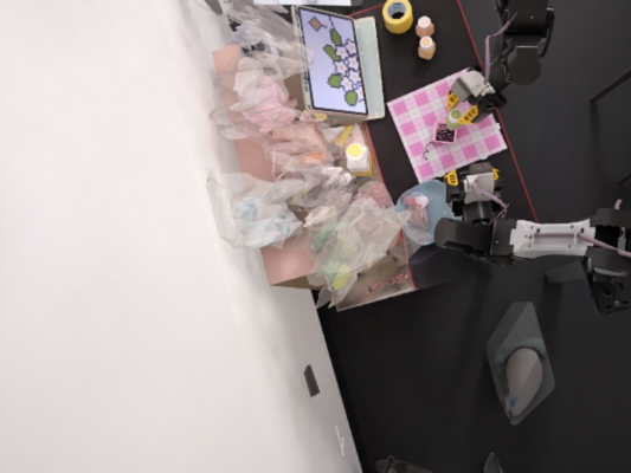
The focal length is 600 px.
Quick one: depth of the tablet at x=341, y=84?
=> 1.38 meters
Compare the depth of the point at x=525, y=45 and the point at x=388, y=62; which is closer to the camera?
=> the point at x=525, y=45
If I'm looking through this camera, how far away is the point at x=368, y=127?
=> 1.43 meters
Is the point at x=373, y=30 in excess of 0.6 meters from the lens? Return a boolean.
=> true
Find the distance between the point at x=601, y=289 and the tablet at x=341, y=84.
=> 0.73 meters
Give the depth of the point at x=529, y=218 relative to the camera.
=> 1.33 meters
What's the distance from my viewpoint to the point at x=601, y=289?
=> 1.27 meters
